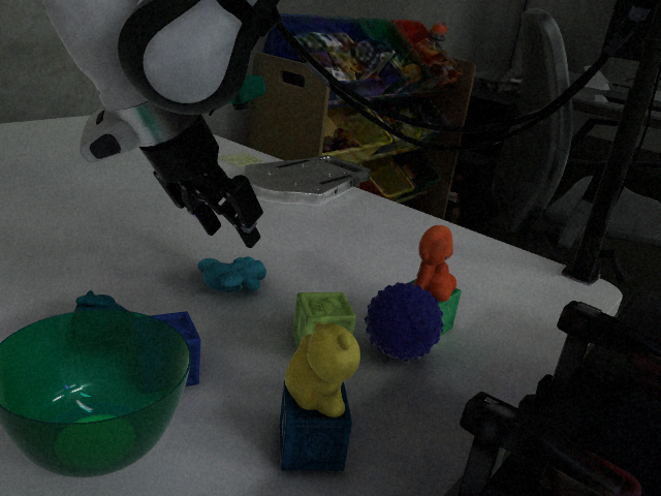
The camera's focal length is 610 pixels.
<question>Could you check which is nearer to the camera, point (162,7) or the green bowl at (106,388)?</question>
<answer>Point (162,7)</answer>
<question>dist the gray metal plate at (334,181) to the purple ball at (400,315)?</question>
<answer>56.8 centimeters</answer>
<question>How far back from the lens is the gray metal plate at (334,181)?</question>
<answer>116.0 centimeters</answer>
<question>From the camera, how far is the dark blue cube at (312,434)?</question>
<answer>49.4 centimeters</answer>
<question>Checking: how far is point (322,106) from my camera right now?</question>
<answer>164.1 centimeters</answer>
<question>What is the distance between the camera and point (261,195)?</question>
<answer>108.2 centimeters</answer>
